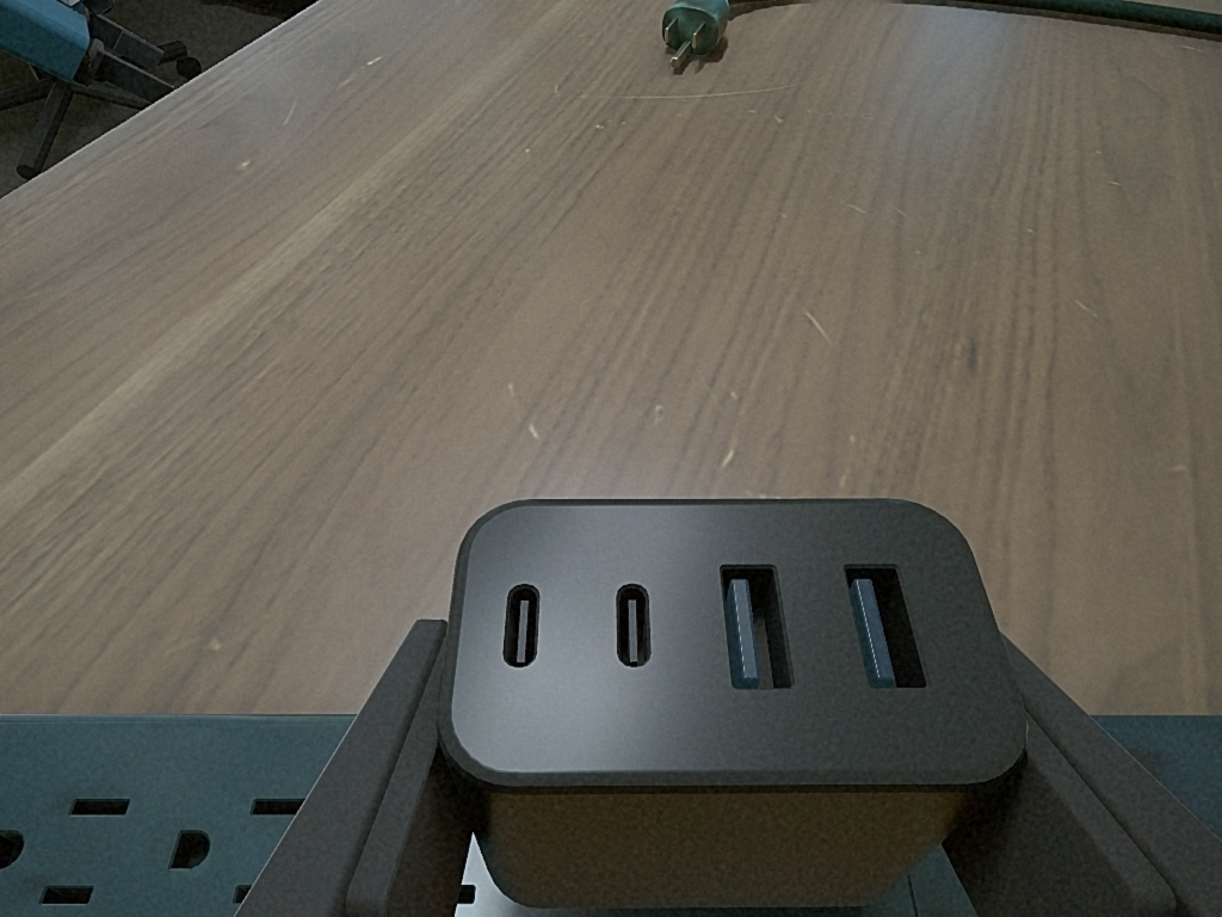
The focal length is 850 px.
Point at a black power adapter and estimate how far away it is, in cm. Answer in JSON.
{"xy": [592, 762], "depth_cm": 7.3}
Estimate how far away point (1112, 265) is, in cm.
28.8
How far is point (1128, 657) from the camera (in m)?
0.193
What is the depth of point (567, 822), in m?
0.078
